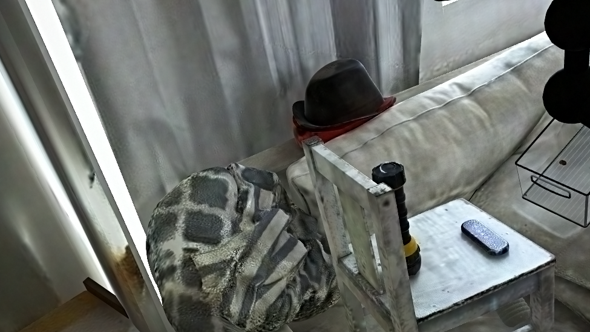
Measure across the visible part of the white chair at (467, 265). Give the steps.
Actual size ≈ 37.0 cm
Edge pixels: (341, 297), (541, 247)
Apparent size = √((541 − 341)² + (297 − 247)²) = 206 px
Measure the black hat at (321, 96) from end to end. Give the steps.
Actual size ≈ 19.4 cm
Edge pixels: (292, 105), (374, 83)
Apparent size = √((374 − 292)² + (105 − 83)²) = 85 px
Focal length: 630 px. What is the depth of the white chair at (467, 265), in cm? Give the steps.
Depth = focal length × actual size / apparent size = 630 × 37.0 / 206 = 113.2 cm
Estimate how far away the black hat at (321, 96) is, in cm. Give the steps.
Depth = focal length × actual size / apparent size = 630 × 19.4 / 85 = 143.8 cm
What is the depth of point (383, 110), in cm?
141.1
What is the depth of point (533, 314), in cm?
111.3
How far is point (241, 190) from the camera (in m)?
1.304
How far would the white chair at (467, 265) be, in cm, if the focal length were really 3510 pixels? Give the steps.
Depth = focal length × actual size / apparent size = 3510 × 37.0 / 206 = 630.4 cm
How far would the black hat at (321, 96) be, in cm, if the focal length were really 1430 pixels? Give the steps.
Depth = focal length × actual size / apparent size = 1430 × 19.4 / 85 = 326.4 cm
